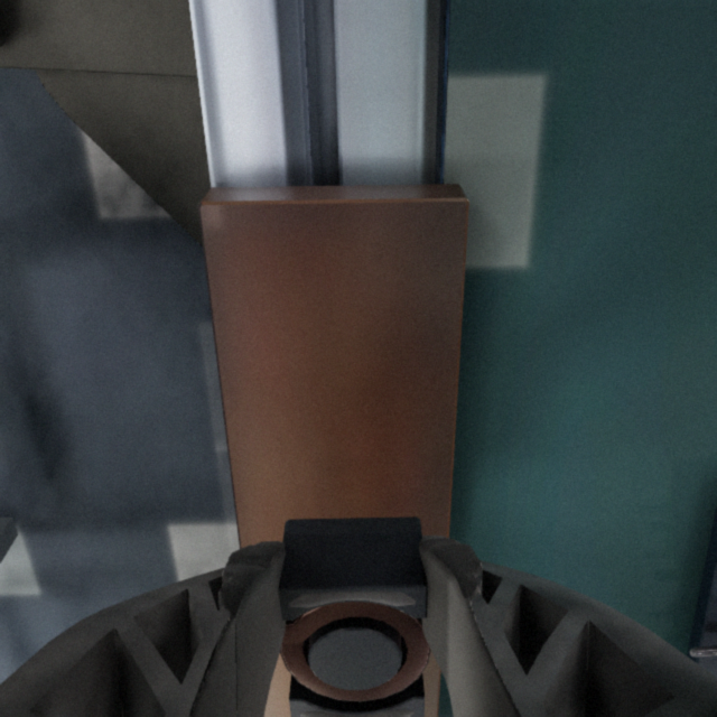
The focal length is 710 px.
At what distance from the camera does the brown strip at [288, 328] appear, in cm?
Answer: 13.3 centimetres.
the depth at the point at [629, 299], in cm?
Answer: 14.3 centimetres.
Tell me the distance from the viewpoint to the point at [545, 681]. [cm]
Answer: 6.5 centimetres.
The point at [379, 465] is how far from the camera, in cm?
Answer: 14.7 centimetres.
